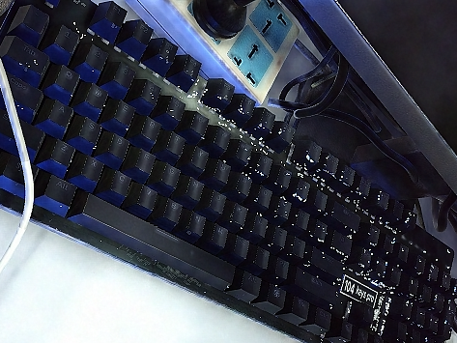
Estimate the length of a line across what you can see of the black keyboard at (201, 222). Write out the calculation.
Actual size ≈ 13.3 cm
Opposite edges: (161, 280), (275, 118)
Apparent size = √((275 − 161)² + (280 − 118)²) = 198 px
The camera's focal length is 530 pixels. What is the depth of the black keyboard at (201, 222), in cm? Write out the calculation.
Depth = focal length × actual size / apparent size = 530 × 13.3 / 198 = 35.6 cm
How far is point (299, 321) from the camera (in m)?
0.368
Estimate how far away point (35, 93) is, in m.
0.278
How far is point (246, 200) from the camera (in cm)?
35.3
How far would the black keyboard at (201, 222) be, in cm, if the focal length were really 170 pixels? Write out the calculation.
Depth = focal length × actual size / apparent size = 170 × 13.3 / 198 = 11.4 cm
